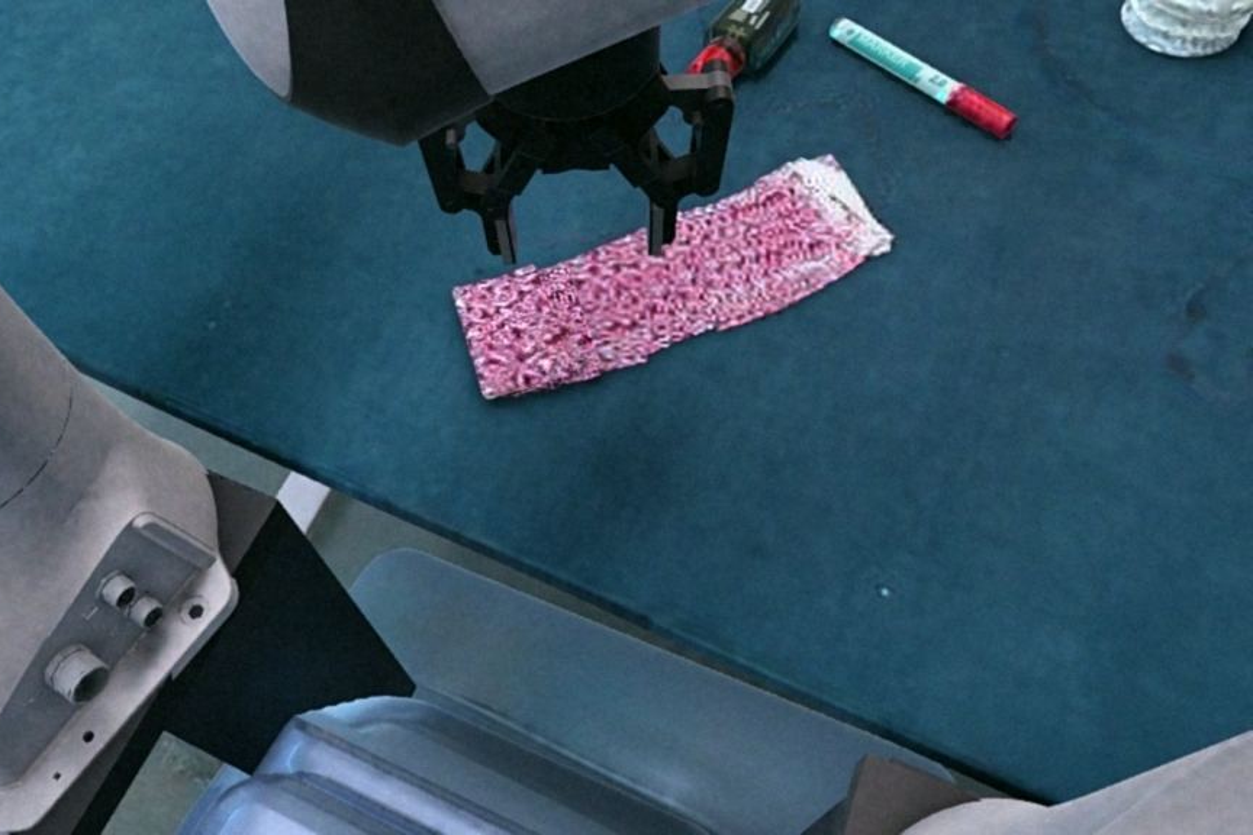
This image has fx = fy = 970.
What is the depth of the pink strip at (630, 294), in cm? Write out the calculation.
Real size ≈ 6.4 cm
Edges: (586, 323), (666, 272)
Size in the image = √((666 − 586)² + (323 − 272)²) = 95 px
Depth = focal length × real size / size in the image = 970 × 6.4 / 95 = 65.3 cm
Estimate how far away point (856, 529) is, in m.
0.529
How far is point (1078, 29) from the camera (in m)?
0.696
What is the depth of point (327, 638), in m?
0.714
